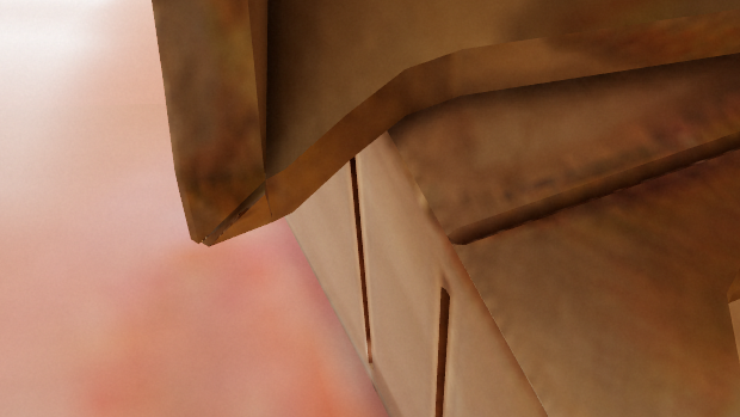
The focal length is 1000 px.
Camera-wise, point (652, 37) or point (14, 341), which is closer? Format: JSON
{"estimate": "point (652, 37)"}
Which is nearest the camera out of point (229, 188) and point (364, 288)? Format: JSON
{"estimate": "point (229, 188)"}
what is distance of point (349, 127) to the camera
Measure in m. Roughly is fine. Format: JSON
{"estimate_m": 0.08}
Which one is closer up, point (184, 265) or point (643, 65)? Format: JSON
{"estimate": "point (643, 65)"}
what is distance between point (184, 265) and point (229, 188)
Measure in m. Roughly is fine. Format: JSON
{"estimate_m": 0.08}
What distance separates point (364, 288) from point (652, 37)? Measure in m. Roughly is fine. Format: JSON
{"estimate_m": 0.05}
